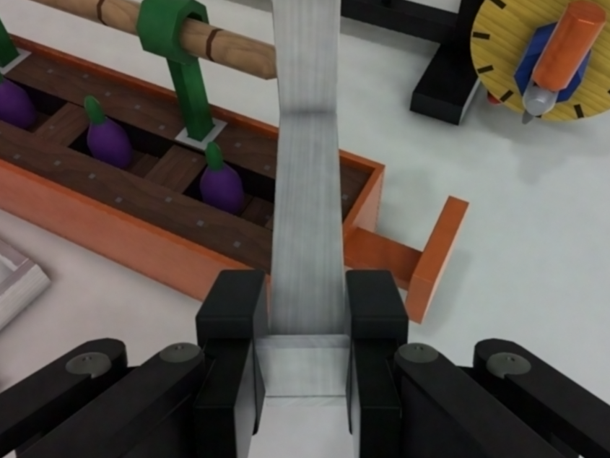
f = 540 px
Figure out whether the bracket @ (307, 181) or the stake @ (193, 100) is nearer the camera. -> The bracket.
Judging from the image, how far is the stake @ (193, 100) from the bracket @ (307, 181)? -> 100 mm.
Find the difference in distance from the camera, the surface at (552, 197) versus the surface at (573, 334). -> 40 mm.
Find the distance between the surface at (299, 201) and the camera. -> 115 mm.
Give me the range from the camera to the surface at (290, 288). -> 102 mm.
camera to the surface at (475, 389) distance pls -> 55 mm.
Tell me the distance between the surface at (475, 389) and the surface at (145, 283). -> 185 mm.
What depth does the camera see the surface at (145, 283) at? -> 221 mm.
